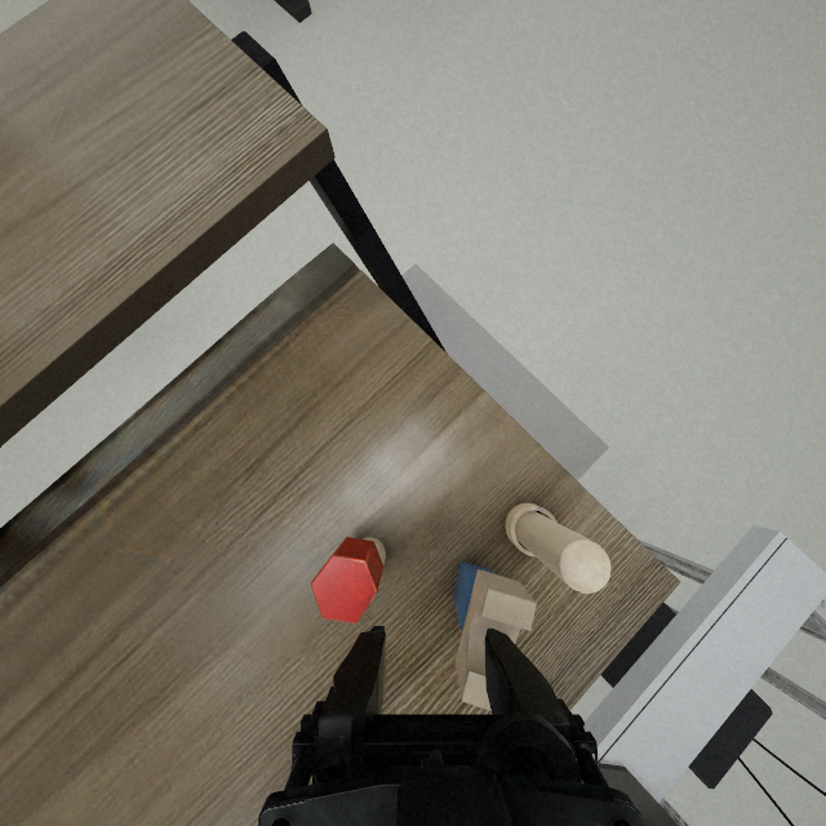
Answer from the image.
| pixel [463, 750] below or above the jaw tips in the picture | Below. |
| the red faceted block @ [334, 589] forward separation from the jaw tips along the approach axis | 4 cm. |
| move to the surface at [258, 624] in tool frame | Left: 14 cm, down: 5 cm and forward: 11 cm. |
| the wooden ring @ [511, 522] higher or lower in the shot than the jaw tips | Higher. |
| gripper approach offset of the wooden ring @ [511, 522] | 9 cm. |
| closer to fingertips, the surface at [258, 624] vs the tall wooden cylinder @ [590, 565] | The tall wooden cylinder @ [590, 565]. |
